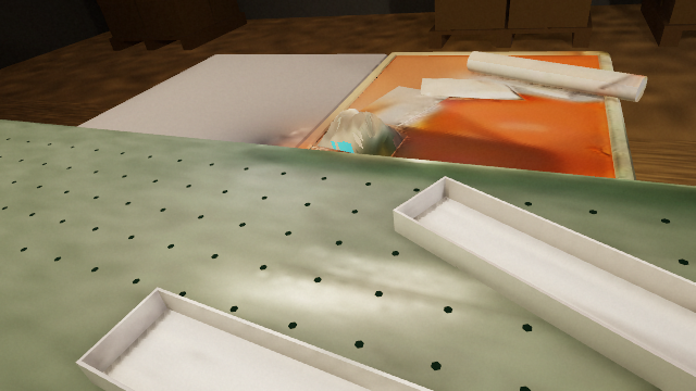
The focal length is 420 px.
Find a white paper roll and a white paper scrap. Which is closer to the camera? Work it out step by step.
White paper roll: at (614, 89), depth ≈ 50.1 cm
White paper scrap: at (499, 93), depth ≈ 55.6 cm
Comparison: 50.1 < 55.6
Answer: white paper roll
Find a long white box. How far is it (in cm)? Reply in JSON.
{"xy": [451, 218], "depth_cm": 29.8}
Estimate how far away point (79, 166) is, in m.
0.447
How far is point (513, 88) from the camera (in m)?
0.578
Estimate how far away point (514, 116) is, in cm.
50.9
